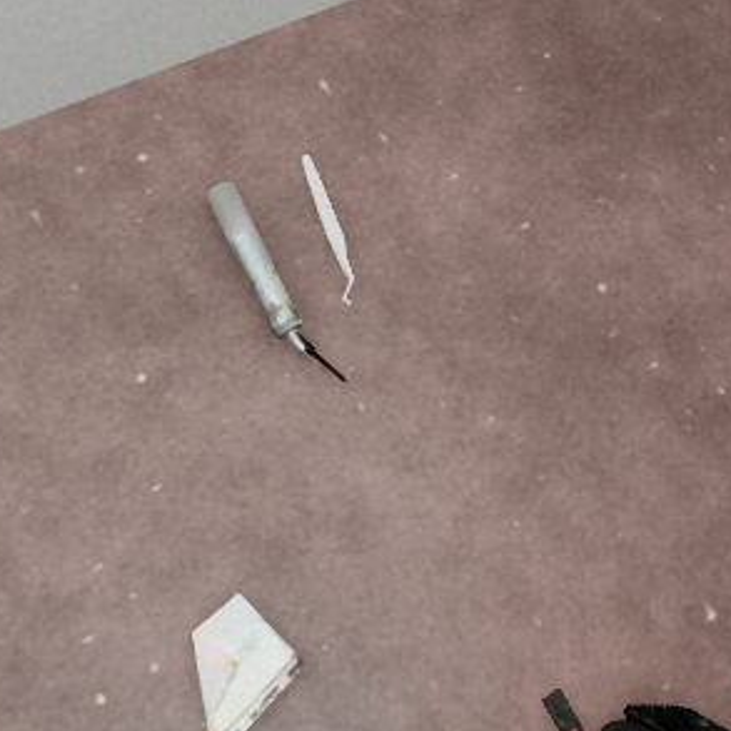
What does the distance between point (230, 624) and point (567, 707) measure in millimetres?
204

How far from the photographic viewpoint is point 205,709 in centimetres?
62.7

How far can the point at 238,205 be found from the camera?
2.351 feet

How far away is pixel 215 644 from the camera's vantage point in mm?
639

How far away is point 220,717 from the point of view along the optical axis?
0.628m

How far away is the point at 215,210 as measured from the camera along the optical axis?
0.720 meters

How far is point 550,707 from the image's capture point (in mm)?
673

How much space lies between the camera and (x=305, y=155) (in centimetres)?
76.1

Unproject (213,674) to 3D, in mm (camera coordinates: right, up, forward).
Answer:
(-85, -170, 634)

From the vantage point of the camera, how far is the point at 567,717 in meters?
0.673

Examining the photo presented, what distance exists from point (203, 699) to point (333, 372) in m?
0.205

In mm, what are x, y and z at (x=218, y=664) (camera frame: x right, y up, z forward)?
(-82, -165, 636)
